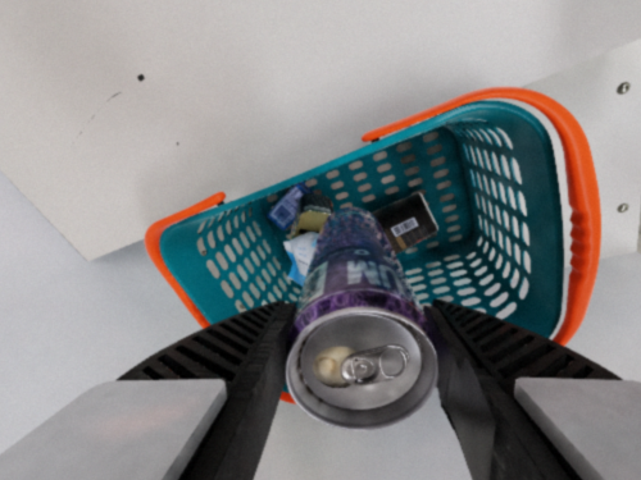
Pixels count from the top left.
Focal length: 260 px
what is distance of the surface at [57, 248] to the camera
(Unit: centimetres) About 35.7 centimetres
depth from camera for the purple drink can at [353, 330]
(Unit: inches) About 3.4 inches
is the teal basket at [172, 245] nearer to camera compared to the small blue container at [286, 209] Yes
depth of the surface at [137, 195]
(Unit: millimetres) About 312 millimetres
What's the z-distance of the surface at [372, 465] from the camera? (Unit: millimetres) About 287 millimetres
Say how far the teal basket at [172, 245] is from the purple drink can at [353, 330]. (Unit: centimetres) About 25.5 centimetres
